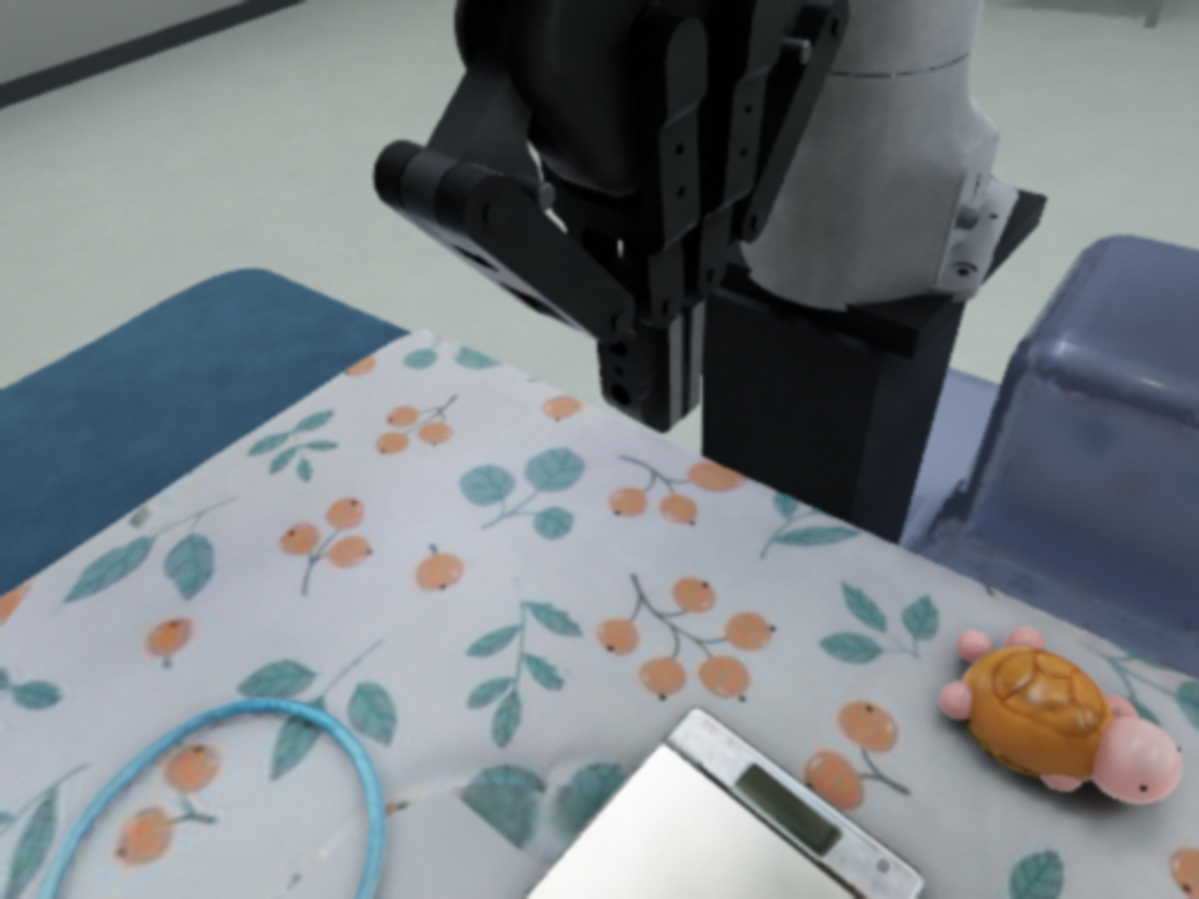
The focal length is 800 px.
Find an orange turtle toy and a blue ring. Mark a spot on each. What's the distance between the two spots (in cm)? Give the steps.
Orange turtle toy: pixel (1015, 689), depth ~ 31.0 cm
Blue ring: pixel (153, 750), depth ~ 34.6 cm
Offset in the image plane ~ 35.6 cm
Depth offset = 34.6 - 31.0 = 3.6 cm
Distance = sqrt(offset in the image plane**2 + depth offset**2) = sqrt(35.6**2 + 3.6**2) = 35.8 cm
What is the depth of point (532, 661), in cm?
36.7
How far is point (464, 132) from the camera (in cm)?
13.2
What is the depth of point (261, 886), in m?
0.307
